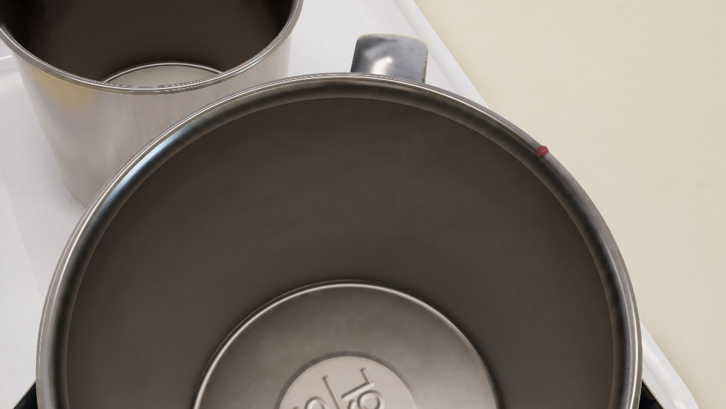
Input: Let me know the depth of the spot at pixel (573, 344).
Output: 11.3 centimetres
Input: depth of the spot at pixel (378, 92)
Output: 11.6 centimetres
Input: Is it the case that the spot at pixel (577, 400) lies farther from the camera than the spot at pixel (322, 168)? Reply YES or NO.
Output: NO
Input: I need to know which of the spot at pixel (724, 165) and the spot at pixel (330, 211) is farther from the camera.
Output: The spot at pixel (724, 165)
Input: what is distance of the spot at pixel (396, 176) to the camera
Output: 13.6 centimetres
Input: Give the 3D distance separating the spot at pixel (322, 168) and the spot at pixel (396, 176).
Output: 1.5 centimetres
